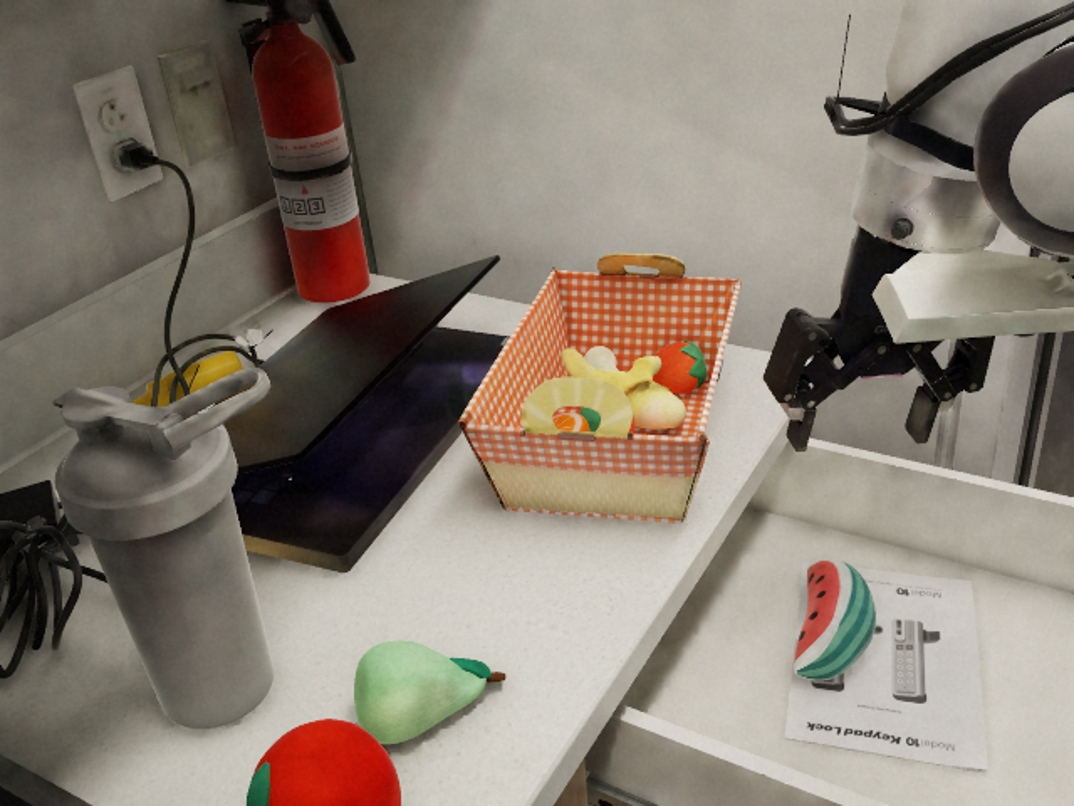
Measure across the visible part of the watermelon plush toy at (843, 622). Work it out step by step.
Actual size ≈ 5.8 cm
Edge pixels: (805, 616), (875, 627)
Size in pixels = √((875 − 805)² + (627 − 616)²) = 71 px
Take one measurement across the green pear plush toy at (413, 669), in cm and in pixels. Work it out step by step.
Actual size ≈ 5.6 cm
Edge pixels: (396, 641), (444, 718)
Size in pixels = √((444 − 396)² + (718 − 641)²) = 91 px
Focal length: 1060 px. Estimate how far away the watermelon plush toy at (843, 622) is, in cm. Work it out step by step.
Depth = focal length × actual size / size in pixels = 1060 × 5.8 / 71 = 86.6 cm
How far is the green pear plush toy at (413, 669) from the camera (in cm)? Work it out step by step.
Depth = focal length × actual size / size in pixels = 1060 × 5.6 / 91 = 65.2 cm
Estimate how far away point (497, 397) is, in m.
0.853
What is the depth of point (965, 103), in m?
0.573
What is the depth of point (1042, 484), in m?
2.233
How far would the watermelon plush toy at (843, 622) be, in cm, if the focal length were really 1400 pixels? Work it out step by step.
Depth = focal length × actual size / size in pixels = 1400 × 5.8 / 71 = 114.4 cm
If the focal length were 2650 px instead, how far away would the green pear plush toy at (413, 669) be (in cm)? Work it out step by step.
Depth = focal length × actual size / size in pixels = 2650 × 5.6 / 91 = 163.1 cm
